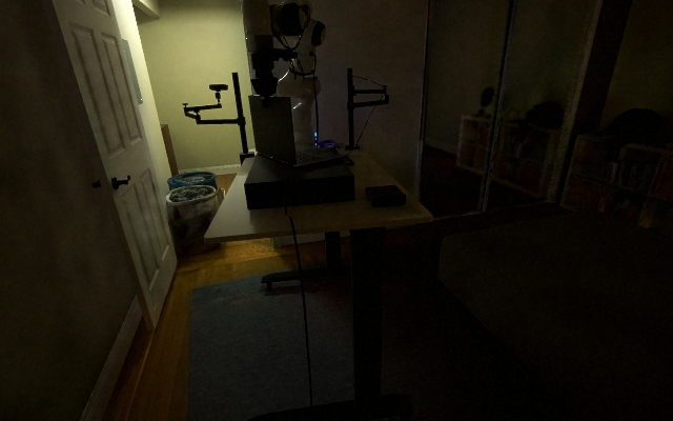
depth reading for pixel (86,413): 1.35 m
depth reading for the white panelled door at pixel (82,63): 1.48 m
depth reading for the black rectangular box at pixel (312,182): 1.06 m
depth reading for the laptop at pixel (270,131): 1.23 m
depth reading for pixel (53,197): 1.34 m
